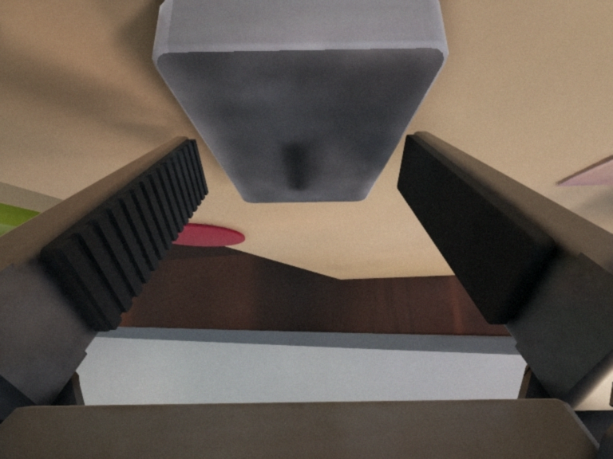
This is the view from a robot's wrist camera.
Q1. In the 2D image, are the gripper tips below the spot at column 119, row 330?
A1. no

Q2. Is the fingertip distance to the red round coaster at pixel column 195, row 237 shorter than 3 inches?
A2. no

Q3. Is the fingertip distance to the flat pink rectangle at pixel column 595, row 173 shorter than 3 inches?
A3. no

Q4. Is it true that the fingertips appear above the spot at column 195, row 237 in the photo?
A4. yes

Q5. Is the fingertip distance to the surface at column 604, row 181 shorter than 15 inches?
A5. yes

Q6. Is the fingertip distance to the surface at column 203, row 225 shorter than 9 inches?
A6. yes

